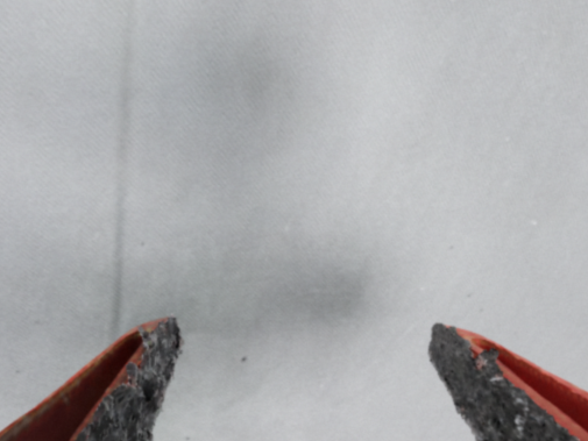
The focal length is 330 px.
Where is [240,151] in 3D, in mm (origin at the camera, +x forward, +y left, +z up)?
(104, 17, 21)

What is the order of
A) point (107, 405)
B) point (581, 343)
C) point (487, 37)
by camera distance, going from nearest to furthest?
point (107, 405)
point (487, 37)
point (581, 343)

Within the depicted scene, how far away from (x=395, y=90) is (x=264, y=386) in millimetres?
124

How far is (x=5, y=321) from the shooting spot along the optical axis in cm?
10.2

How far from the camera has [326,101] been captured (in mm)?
106

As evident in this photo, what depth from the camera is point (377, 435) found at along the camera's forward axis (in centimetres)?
16.4

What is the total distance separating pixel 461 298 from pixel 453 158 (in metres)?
0.063

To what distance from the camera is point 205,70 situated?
9.5 centimetres

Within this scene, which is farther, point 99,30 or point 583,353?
point 583,353

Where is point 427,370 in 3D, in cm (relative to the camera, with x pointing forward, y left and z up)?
(15.7, -6.3, -7.2)

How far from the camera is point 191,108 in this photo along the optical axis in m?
0.097

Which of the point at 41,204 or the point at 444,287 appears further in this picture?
the point at 444,287

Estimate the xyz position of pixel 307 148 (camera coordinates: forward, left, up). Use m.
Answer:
(0.109, -0.004, 0.023)

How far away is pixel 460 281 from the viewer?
0.470 feet

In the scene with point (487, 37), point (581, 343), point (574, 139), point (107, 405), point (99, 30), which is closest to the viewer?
point (107, 405)

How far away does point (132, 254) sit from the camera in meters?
0.105

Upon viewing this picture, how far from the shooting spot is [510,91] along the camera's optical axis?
0.121m

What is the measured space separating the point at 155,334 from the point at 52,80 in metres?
0.073

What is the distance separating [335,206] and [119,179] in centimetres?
7.1

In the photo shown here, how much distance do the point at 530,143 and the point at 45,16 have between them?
0.518ft

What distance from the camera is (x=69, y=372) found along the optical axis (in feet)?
0.370

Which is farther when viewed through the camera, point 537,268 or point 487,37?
point 537,268

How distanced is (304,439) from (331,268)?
9.1 cm
